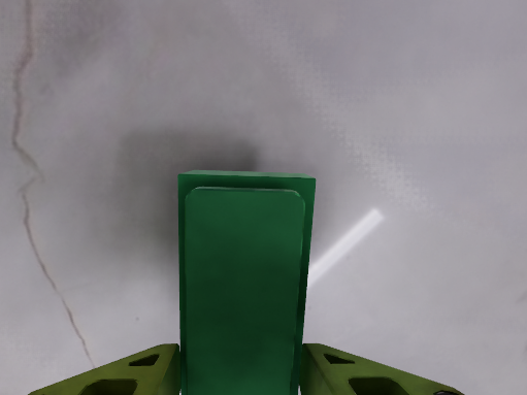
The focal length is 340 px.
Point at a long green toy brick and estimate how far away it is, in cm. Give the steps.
Pixel: (255, 317)
Edges: (179, 292), (306, 296)
Span in pixels = sqrt((306 - 179)**2 + (296 - 292)**2) = 127 px
True span ~ 3.2 cm
Depth = focal length * true span / span in pixels = 340 * 3.2 / 127 = 8.6 cm
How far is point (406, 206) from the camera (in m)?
0.12
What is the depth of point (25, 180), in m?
0.11
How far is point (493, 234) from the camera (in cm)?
12.7
